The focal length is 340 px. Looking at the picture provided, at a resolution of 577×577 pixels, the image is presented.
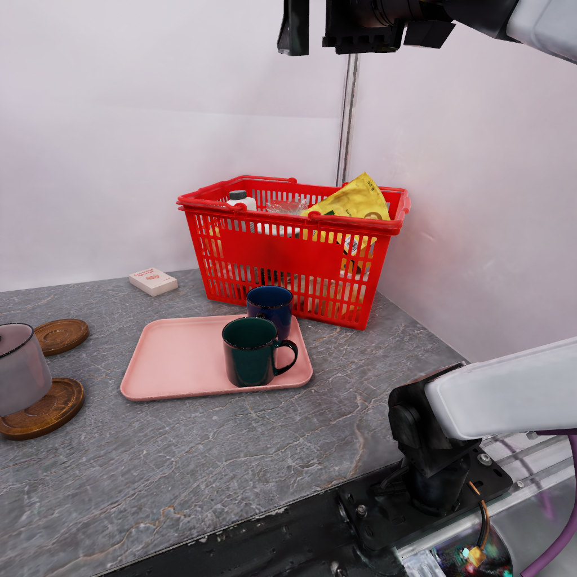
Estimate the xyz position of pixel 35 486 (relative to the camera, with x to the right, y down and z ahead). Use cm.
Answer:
(-29.8, 23.3, 40.1)

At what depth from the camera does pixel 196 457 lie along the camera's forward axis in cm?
43.9

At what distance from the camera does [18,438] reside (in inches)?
17.81

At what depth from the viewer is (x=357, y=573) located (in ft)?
1.080

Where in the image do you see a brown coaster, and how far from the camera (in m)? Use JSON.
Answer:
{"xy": [71, 334], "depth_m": 0.655}

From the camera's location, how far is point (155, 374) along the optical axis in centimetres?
56.9

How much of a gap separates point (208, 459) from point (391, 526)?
0.749 feet

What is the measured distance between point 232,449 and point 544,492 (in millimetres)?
383

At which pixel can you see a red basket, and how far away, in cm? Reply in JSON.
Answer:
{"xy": [265, 252], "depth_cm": 68.4}

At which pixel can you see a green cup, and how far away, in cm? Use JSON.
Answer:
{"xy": [251, 354], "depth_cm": 50.6}

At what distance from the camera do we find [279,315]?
621mm

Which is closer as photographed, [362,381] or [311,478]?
[311,478]

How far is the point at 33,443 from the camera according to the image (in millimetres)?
453

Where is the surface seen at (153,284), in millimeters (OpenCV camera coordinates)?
(-325, -9, 820)

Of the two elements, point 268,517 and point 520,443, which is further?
point 520,443

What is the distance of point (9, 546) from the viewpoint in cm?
34.6

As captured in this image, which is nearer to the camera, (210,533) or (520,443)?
(210,533)

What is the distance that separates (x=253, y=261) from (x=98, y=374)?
1.133 ft

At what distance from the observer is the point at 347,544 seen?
1.155 ft

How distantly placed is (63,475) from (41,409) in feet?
0.424
